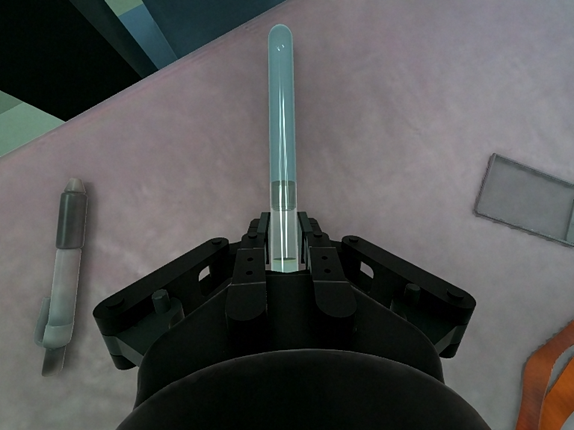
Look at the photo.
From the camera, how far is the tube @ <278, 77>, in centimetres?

15.7

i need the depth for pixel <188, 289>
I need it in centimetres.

9.2

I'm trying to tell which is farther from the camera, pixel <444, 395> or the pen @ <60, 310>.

pen @ <60, 310>

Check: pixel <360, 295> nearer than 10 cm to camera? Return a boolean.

True

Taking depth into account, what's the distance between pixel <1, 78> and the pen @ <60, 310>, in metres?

0.295

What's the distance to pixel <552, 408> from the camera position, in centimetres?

17.6

